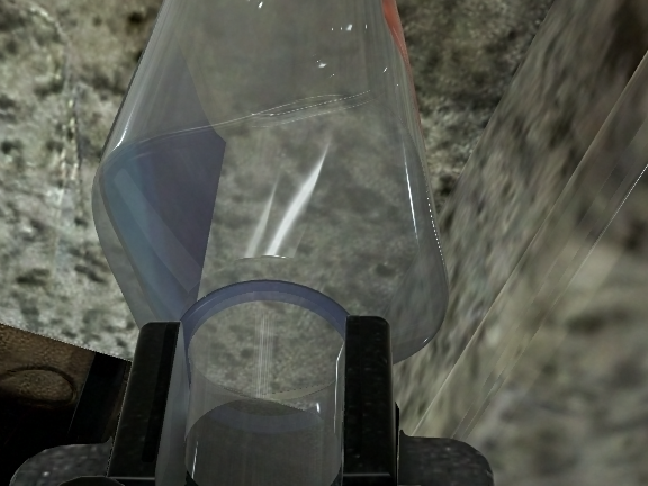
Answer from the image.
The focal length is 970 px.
I'd like the distance from the camera to the spot at (507, 443). Tell me briefly.
Answer: Depth: 23.0 cm.
So how far away from us is the spot at (87, 219) in this picture? Tell me briefly.
Answer: About 33.0 cm from the camera.
Which of the spot at (419, 375) and the spot at (577, 243) is the camera farther from? Tell me briefly.
Answer: Looks like the spot at (419, 375).
Are the camera and the spot at (432, 96) less than 52 cm apart?
Answer: Yes
Tell me the distance from the camera to the spot at (478, 133). Answer in a sentence.
Answer: I'd say 31.3 cm.
